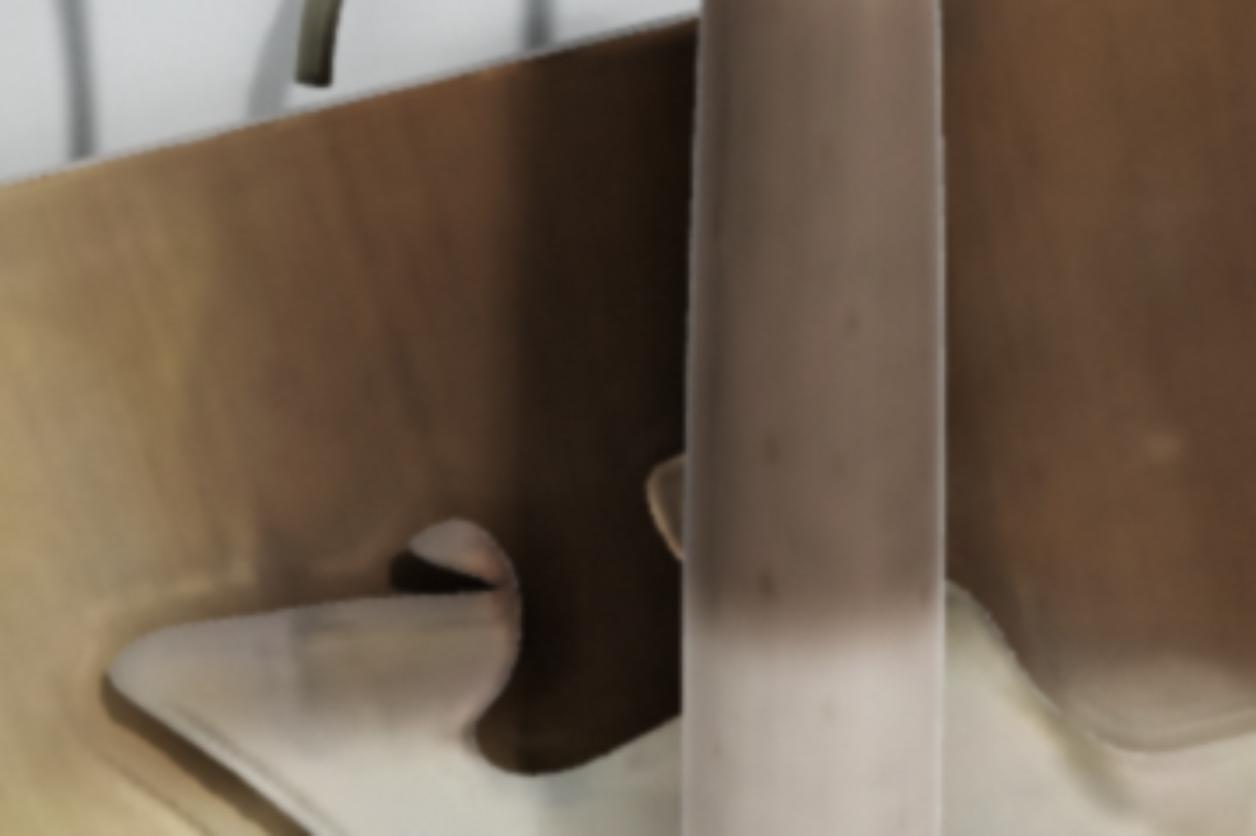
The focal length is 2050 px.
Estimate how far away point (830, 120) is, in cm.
17.1
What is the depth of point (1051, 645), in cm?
22.0
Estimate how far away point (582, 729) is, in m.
0.224
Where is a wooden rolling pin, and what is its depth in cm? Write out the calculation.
Location: (809, 519)
Opposite edges: (683, 750), (941, 750)
Size in the image = 941 - 683 = 258 px
Real size ≈ 2.5 cm
Depth = focal length × real size / size in the image = 2050 × 2.5 / 258 = 19.9 cm
